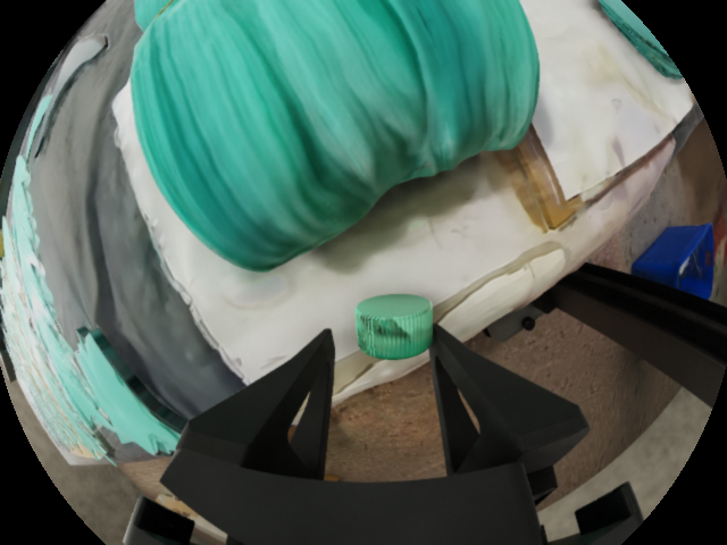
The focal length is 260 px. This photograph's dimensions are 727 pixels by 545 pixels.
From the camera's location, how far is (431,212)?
0.112 meters

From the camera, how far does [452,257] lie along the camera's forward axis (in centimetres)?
11.6

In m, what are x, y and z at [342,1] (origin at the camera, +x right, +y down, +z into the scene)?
(-0.005, -0.068, 0.039)

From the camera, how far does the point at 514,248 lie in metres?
0.112

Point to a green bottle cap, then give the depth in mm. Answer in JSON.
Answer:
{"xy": [390, 335], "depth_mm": 89}

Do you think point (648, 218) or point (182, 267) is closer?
point (182, 267)

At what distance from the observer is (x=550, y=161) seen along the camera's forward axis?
9.2 cm

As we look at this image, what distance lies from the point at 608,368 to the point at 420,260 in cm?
168.3

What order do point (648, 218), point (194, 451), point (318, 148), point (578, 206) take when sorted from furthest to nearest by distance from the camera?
point (648, 218) → point (578, 206) → point (318, 148) → point (194, 451)

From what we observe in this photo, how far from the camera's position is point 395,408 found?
100.8cm

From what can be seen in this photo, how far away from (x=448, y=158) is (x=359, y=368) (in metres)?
0.107

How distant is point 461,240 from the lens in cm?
11.4

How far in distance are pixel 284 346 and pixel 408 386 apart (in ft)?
3.220

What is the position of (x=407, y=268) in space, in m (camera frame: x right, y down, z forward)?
(0.020, -0.002, 0.118)

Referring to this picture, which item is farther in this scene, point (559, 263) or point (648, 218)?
point (648, 218)

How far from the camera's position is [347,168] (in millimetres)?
69

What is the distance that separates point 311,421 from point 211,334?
85mm

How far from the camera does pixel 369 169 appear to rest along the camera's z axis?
70 mm
